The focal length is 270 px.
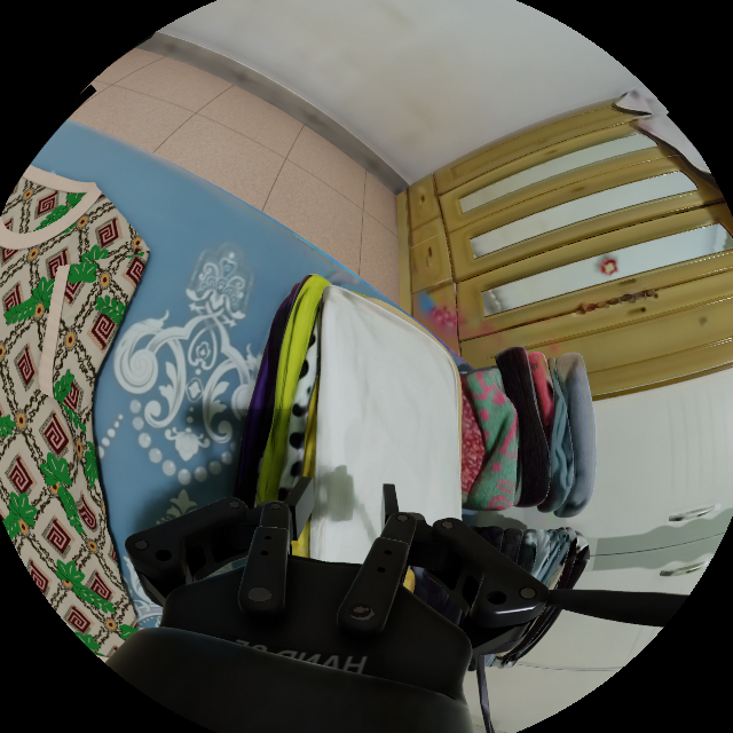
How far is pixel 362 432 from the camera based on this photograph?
257mm

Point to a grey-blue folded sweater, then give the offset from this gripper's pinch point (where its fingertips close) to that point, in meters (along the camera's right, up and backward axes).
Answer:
(575,411), offset (0.439, -0.017, -0.290)

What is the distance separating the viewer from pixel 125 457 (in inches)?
7.47

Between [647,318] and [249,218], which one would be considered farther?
[647,318]

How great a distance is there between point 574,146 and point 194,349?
1668mm

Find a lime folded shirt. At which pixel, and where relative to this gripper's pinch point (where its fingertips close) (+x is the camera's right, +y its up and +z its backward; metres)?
[292,367], offset (-0.064, 0.075, -0.123)

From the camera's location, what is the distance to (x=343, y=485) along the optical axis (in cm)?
22.6

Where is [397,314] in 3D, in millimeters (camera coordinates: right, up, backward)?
(42, 70, -362)

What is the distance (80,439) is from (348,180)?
160.3cm

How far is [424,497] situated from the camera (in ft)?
0.951

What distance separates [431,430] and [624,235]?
106.2cm

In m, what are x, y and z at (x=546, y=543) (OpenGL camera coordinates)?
(0.367, -0.360, -0.387)

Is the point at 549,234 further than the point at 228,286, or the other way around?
the point at 549,234

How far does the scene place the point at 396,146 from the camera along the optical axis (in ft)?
4.160

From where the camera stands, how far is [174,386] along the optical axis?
0.808 feet

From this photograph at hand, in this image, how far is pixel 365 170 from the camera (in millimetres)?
1450

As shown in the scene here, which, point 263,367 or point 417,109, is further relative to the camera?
point 417,109

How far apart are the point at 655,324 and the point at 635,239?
1.107 ft

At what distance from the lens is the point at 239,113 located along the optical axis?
803 millimetres
